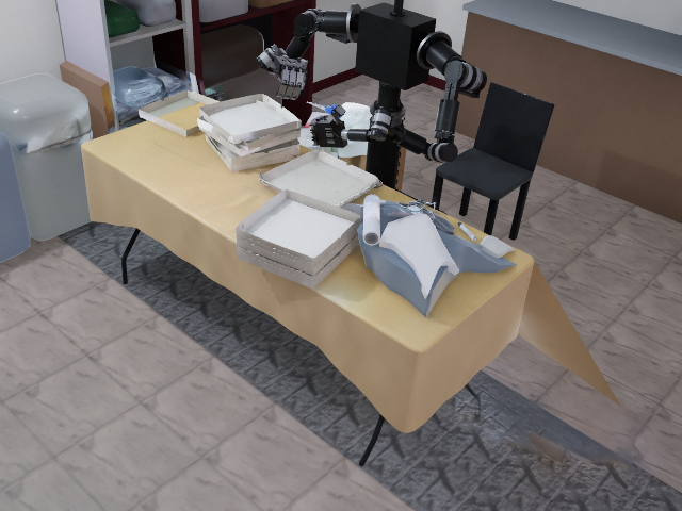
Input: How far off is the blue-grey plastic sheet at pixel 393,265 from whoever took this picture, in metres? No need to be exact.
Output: Maybe 2.6 m.
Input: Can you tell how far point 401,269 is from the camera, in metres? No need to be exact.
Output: Depth: 2.6 m.
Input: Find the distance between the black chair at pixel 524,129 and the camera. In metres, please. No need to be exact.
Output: The depth is 4.1 m.
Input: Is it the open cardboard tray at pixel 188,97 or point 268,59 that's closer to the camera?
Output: The nearer one is point 268,59.
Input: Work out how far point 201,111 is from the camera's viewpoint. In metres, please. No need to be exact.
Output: Maybe 3.4 m.
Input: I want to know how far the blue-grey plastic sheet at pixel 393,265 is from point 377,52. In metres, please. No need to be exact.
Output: Just about 1.1 m.
